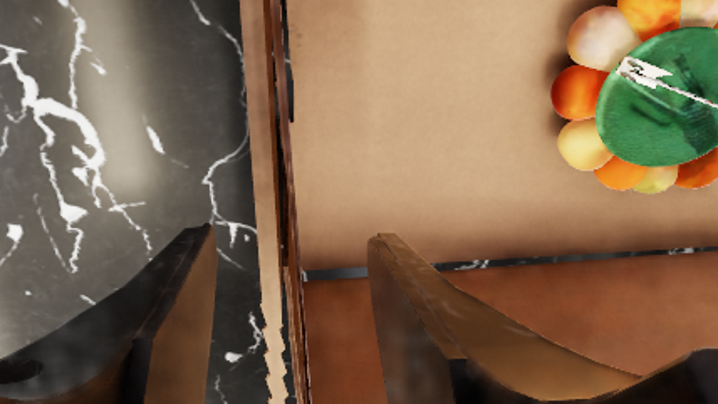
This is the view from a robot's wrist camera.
[request] Please estimate the fingertips' distance from point 265,86. No need to be exact.
[reply] Around 3 centimetres, I'd say.
[request] Give me the side offset to point 371,4, measured from the fingertips. No need to be exact.
[reply] I'd say 2 centimetres right.
[request] Robot self-check: advance 5 centimetres in gripper direction; still short of point 371,4?
[reply] yep
